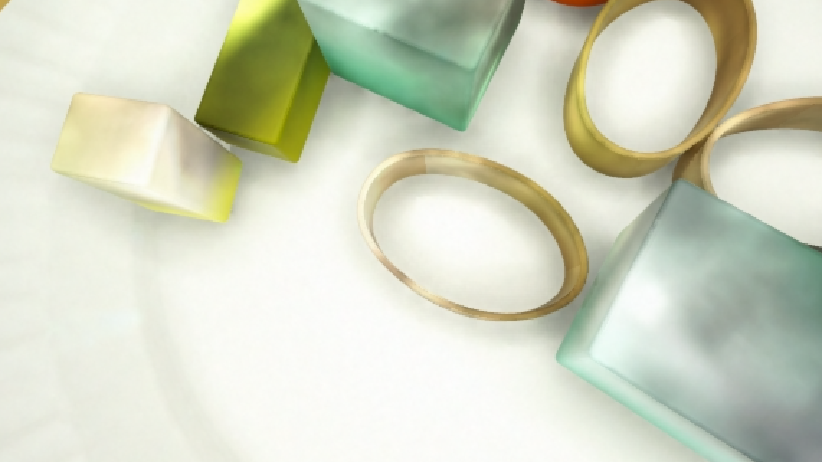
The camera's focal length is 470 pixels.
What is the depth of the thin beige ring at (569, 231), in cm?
8.7
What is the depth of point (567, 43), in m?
0.104
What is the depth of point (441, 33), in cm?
7.5
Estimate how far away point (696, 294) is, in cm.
6.5
